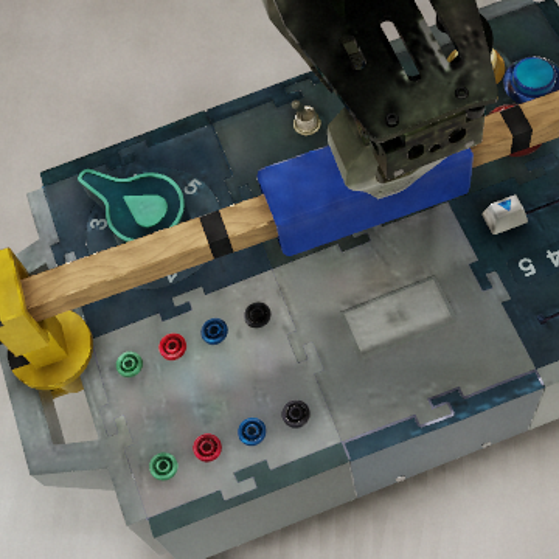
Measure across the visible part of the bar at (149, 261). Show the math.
Physical span ≈ 2.1 cm
Endpoints: (141, 237), (155, 279)
Span in pixels = √((155 − 141)² + (279 − 237)²) = 44 px
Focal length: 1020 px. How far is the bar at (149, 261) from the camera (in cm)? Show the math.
Distance = focal length × physical span / span in pixels = 1020 × 2.1 / 44 = 48.7 cm
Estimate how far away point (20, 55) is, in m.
0.73
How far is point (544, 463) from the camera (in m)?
0.56
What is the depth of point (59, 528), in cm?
57.4
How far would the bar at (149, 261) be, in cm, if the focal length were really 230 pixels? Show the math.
Distance = focal length × physical span / span in pixels = 230 × 2.1 / 44 = 11.0 cm
